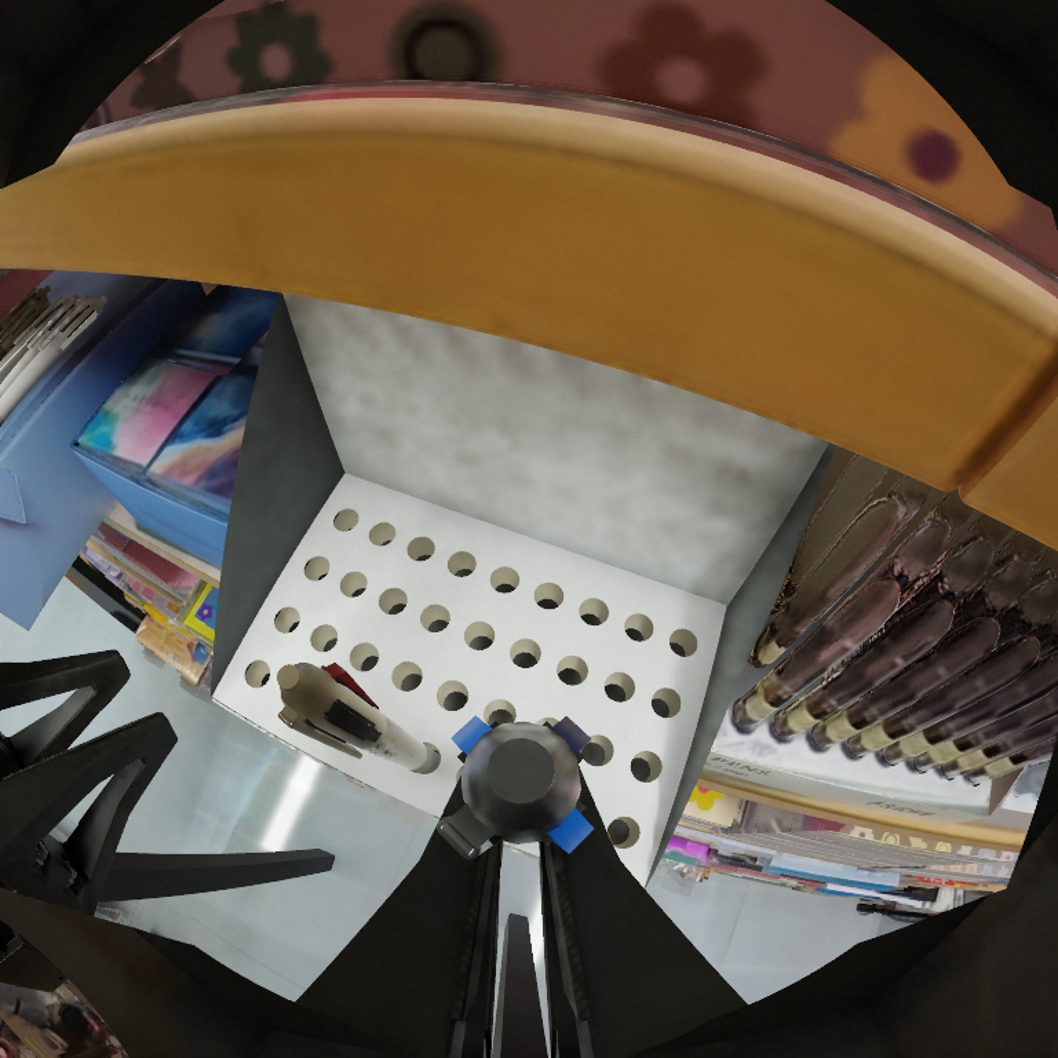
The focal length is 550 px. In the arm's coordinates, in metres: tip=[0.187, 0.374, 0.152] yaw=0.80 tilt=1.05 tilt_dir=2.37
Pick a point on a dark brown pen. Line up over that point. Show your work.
Dark brown pen: at (852, 550)
Spot straight below the gripper: (517, 792)
Gap right in the picture ≈ 0.091 m
Gap up in the picture ≈ 0.051 m
Picture right, in the arm's axes = (cos(yaw), sin(yaw)) = (cos(0.80), sin(0.80)) = (0.697, 0.717)
Picture up, in the arm's axes = (-sin(yaw), cos(yaw)) = (-0.717, 0.697)
Move = gap right × picture right + gap up × picture up = 0.091 × (0.697, 0.717) + 0.051 × (-0.717, 0.697) = (0.027, 0.101) m
New position = tip + move = (0.187, 0.374) + (0.027, 0.101) = (0.214, 0.475) m
Length of the move = √(0.027² + 0.101²) = 0.105 m
Lined up to begin with (within 0.02 m)? 0.105 ≥ 0.02, so no
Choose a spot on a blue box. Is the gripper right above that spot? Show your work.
Blue box: at (159, 514)
Spot straight below the gripper: (517, 792)
Gap right in the picture ≈ -0.177 m
Gap up in the picture ≈ 0.109 m
Picture right, in the arm's axes = (cos(yaw), sin(yaw)) = (cos(0.80), sin(0.80)) = (0.697, 0.717)
Picture up, in the arm's axes = (-sin(yaw), cos(yaw)) = (-0.717, 0.697)
Move = gap right × picture right + gap up × picture up = -0.177 × (0.697, 0.717) + 0.109 × (-0.717, 0.697) = (-0.202, -0.051) m
New position = tip + move = (0.187, 0.374) + (-0.202, -0.051) = (-0.015, 0.323) m
Length of the move = √((-0.202)² + (-0.051)²) = 0.208 m
Lined up (within 0.02 m)? 0.208 ≥ 0.02, so no
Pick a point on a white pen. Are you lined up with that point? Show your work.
White pen: at (79, 314)
Spot straight below the gripper: (517, 792)
Gap right in the picture ≈ -0.251 m
Gap up in the picture ≈ 0.202 m
Picture right, in the arm's axes = (cos(yaw), sin(yaw)) = (cos(0.80), sin(0.80)) = (0.697, 0.717)
Picture up, in the arm's axes = (-sin(yaw), cos(yaw)) = (-0.717, 0.697)
Move = gap right × picture right + gap up × picture up = -0.251 × (0.697, 0.717) + 0.202 × (-0.717, 0.697) = (-0.320, -0.039) m
New position = tip + move = (0.187, 0.374) + (-0.320, -0.039) = (-0.133, 0.335) m
Length of the move = √((-0.320)² + (-0.039)²) = 0.322 m
Lined up (within 0.02 m)? 0.322 ≥ 0.02, so no
